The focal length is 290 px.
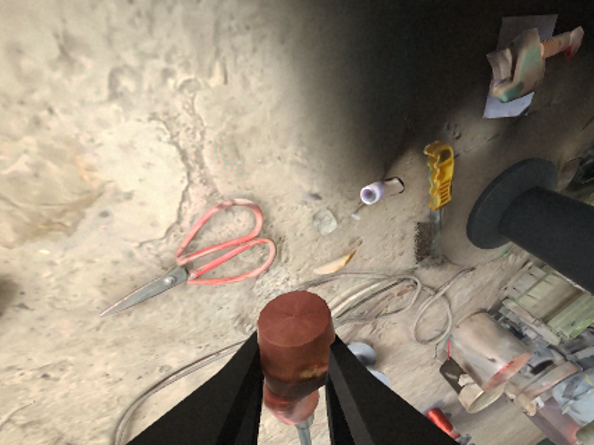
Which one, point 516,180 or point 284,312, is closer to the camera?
point 284,312

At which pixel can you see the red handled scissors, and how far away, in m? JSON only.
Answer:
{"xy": [177, 270], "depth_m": 0.296}

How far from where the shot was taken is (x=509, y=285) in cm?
59.6

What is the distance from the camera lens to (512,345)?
1.730 ft

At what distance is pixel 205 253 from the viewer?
11.82 inches

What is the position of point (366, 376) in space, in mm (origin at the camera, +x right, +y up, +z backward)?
(17, -38, -72)

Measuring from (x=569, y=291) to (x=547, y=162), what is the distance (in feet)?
0.879

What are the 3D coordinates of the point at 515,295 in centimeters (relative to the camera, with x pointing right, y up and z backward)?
(43.5, -14.7, -59.2)

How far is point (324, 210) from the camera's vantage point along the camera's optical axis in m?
0.341

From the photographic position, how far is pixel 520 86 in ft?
1.052

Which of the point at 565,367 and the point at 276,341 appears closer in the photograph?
the point at 276,341

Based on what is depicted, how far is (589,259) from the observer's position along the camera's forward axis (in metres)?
0.347

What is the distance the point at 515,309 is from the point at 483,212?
268 mm

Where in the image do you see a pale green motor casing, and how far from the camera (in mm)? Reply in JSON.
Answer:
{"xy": [558, 314], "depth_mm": 527}

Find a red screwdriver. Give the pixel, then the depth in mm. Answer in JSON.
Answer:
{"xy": [291, 360], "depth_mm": 84}

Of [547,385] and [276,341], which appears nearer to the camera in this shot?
[276,341]

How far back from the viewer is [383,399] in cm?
6.2

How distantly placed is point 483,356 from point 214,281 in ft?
1.666

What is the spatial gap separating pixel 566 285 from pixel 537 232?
0.242 metres

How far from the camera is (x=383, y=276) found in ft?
1.470
